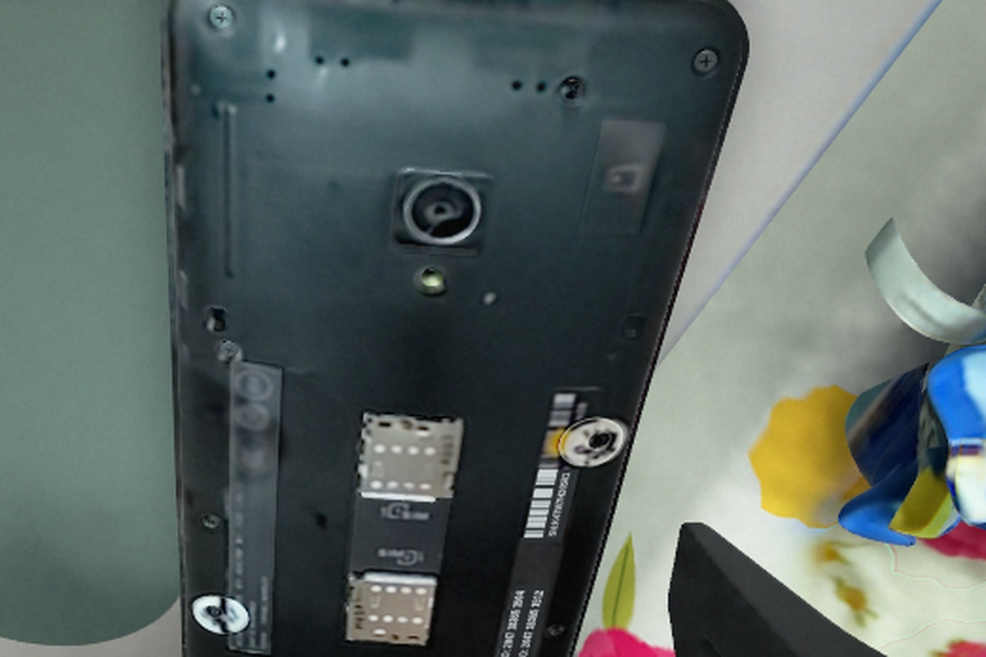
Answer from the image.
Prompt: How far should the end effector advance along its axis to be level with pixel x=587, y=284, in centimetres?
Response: 2.7 centimetres

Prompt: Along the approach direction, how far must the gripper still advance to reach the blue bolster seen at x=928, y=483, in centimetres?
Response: 10.1 centimetres

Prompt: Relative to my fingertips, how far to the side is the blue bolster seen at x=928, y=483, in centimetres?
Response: right: 13.4 centimetres

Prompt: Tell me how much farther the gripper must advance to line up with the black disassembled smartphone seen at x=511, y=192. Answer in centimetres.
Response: 2.5 centimetres

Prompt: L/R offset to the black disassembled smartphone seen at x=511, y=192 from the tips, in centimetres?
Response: right: 2.4 centimetres

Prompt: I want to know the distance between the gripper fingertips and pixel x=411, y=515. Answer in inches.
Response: 1.5 inches

